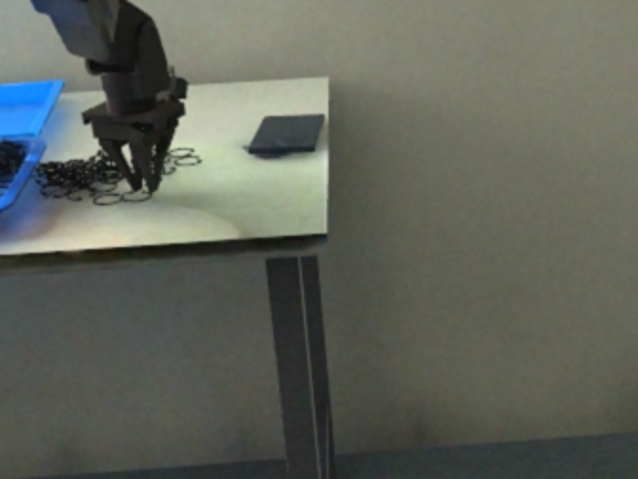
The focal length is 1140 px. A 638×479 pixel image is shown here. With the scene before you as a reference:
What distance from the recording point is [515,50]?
1861 millimetres

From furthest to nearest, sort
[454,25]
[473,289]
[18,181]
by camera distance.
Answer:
[473,289]
[454,25]
[18,181]

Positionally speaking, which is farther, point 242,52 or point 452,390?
point 452,390

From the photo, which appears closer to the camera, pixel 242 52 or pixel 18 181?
pixel 18 181

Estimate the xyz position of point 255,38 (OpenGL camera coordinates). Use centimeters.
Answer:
(-10.2, 32.4, -186.2)

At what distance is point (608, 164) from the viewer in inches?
76.09

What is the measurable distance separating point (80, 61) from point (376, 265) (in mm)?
601

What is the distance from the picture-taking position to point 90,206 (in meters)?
1.37

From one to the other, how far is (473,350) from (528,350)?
0.10 metres

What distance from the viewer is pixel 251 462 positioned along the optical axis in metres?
2.16

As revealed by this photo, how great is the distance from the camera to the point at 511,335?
6.753 feet

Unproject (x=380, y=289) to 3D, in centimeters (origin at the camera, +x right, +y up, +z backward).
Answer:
(11.0, -9.0, -202.7)

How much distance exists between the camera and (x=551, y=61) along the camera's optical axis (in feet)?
6.13

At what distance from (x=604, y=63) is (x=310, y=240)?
84.8 cm

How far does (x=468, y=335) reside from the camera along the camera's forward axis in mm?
2059

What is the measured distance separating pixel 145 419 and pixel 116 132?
36.71 inches

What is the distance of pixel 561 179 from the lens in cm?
194.4

